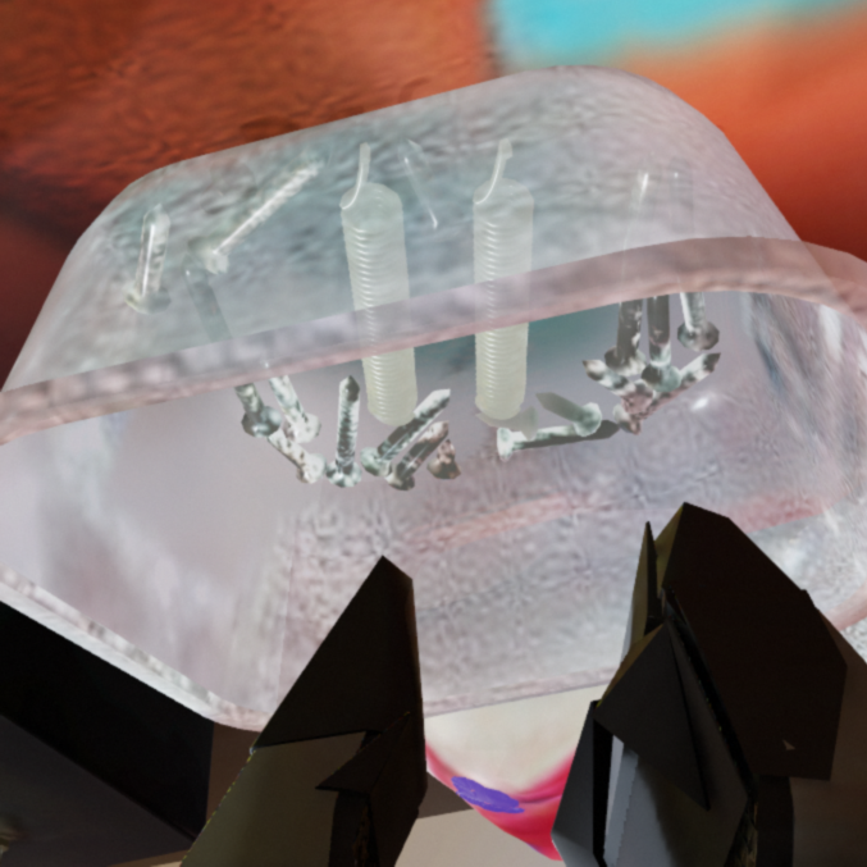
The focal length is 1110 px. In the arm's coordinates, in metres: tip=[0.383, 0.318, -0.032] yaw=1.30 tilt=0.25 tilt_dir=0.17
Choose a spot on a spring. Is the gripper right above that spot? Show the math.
Spring: pixel (492, 347)
Going straight down, the gripper lands at: (456, 218)
Error right in the image: about 0.005 m
Error up in the image: about -0.021 m
Image right, in the arm's axes = (cos(yaw), sin(yaw)) = (cos(1.30), sin(1.30)) = (0.267, 0.964)
Image up, in the arm's axes = (-sin(yaw), cos(yaw)) = (-0.964, 0.267)
Move = error right * image right + error up * image up = 0.005 * (0.267, 0.964) + (-0.021) * (-0.964, 0.267) = (0.022, -0.001) m
Goal = tip + move = (0.383, 0.318) + (0.022, -0.001) = (0.405, 0.317) m
Length of the move = sqrt(0.022^2 + (-0.001)^2) = 0.022 m
Lined up (within 0.02 m)? 0.022 >= 0.02, so no
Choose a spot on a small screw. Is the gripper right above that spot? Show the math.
Small screw: pixel (409, 460)
Going straight down, the gripper lands at: (456, 218)
Error right in the image: about -0.011 m
Error up in the image: about -0.059 m
Image right, in the arm's axes = (cos(yaw), sin(yaw)) = (cos(1.30), sin(1.30)) = (0.267, 0.964)
Image up, in the arm's axes = (-sin(yaw), cos(yaw)) = (-0.964, 0.267)
Move = error right * image right + error up * image up = -0.011 * (0.267, 0.964) + (-0.059) * (-0.964, 0.267) = (0.054, -0.026) m
Goal = tip + move = (0.383, 0.318) + (0.054, -0.026) = (0.437, 0.292) m
Length of the move = sqrt(0.054^2 + (-0.026)^2) = 0.060 m
Lined up (within 0.02 m)? 0.060 >= 0.02, so no
